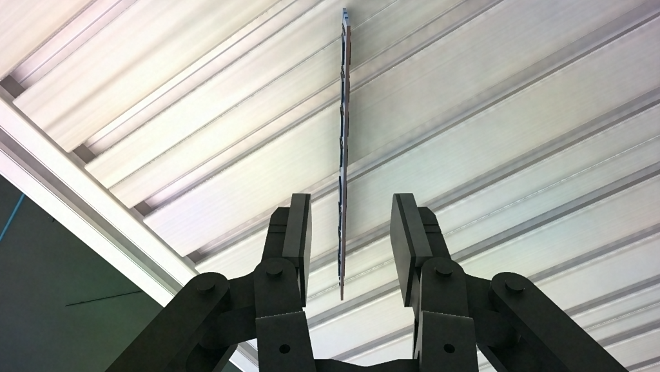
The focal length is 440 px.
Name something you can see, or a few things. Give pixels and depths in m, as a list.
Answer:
- blue memory module [347,53]: 0.156 m

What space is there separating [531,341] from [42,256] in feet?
4.93

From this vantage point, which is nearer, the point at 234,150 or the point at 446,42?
the point at 446,42

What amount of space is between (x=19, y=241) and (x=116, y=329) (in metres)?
0.42

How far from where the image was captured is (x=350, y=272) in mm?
254

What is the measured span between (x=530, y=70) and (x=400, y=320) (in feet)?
0.53

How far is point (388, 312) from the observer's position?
0.27 metres

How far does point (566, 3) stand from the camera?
0.576ft

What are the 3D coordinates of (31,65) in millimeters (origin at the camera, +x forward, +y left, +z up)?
(201, 136, 55)

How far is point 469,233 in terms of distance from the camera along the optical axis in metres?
0.24

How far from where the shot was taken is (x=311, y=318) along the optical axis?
291mm

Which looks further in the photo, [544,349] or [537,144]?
[537,144]

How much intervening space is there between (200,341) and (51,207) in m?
0.15

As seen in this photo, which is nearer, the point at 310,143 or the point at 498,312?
the point at 498,312

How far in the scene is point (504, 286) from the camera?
121mm

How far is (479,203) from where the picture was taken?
0.747ft

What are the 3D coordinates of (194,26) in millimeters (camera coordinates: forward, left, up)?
(180, 55, 65)

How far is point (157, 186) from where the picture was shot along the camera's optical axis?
0.727 ft
